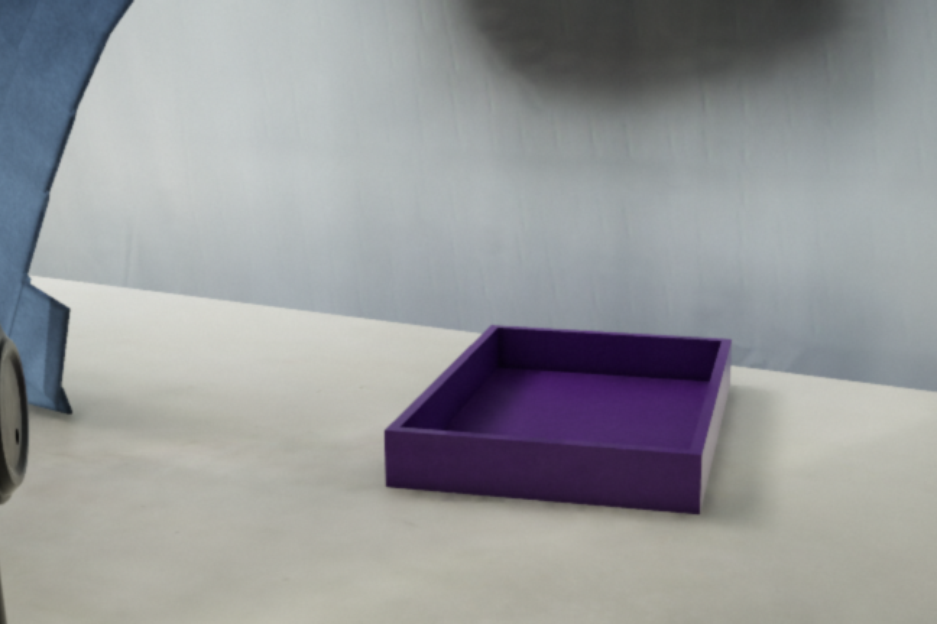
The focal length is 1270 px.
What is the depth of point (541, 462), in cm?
79.2
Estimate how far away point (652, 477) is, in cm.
77.8
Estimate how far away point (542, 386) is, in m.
1.021
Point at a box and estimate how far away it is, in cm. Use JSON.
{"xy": [600, 384], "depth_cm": 102.6}
